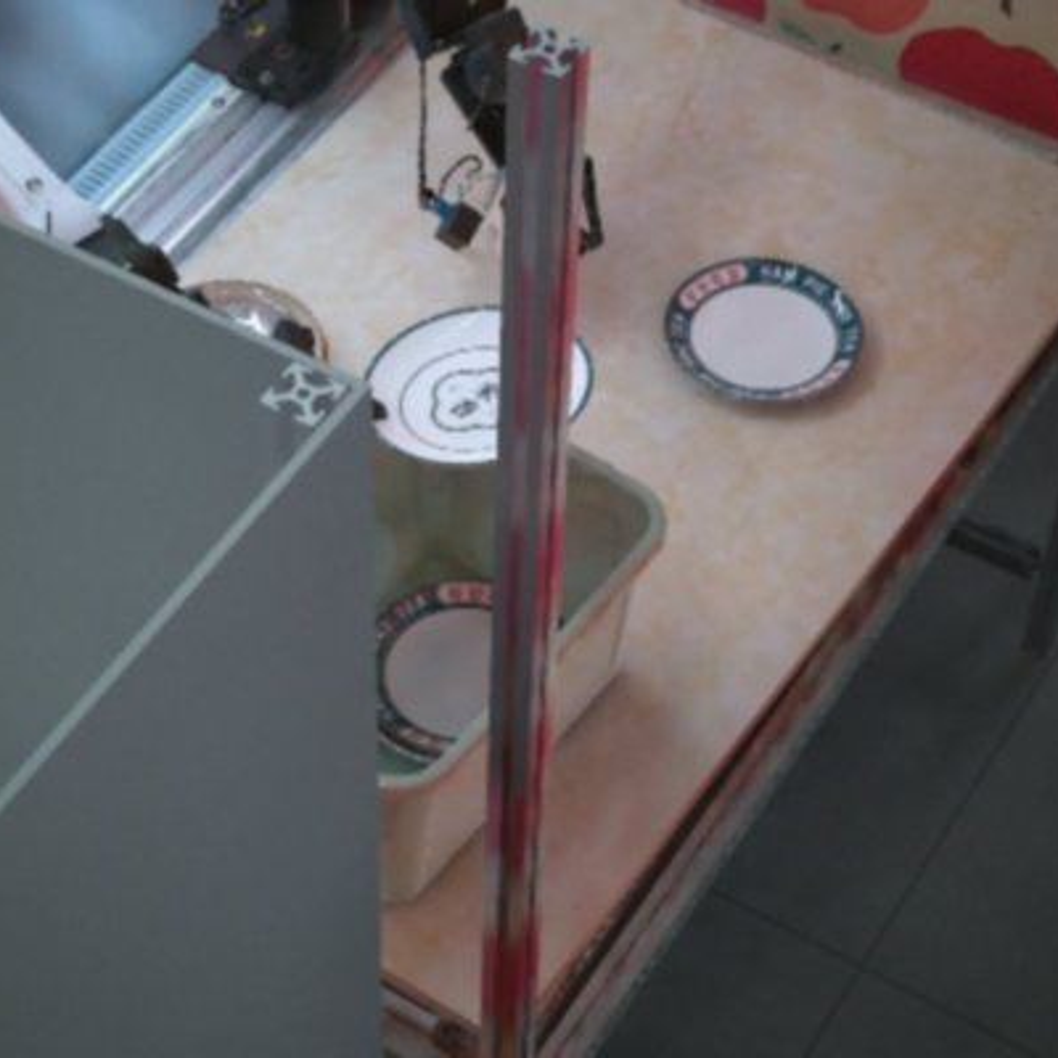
<question>Where along the depth axis is the white plate at <789, 355>, counting from the camera?
(A) 3.73 metres
(B) 2.67 metres
(C) 5.23 metres</question>
<answer>(B) 2.67 metres</answer>
<question>Edge to edge, how wide is the white plate at <789, 355>?
(A) 0.18 metres
(B) 0.27 metres</question>
<answer>(A) 0.18 metres</answer>
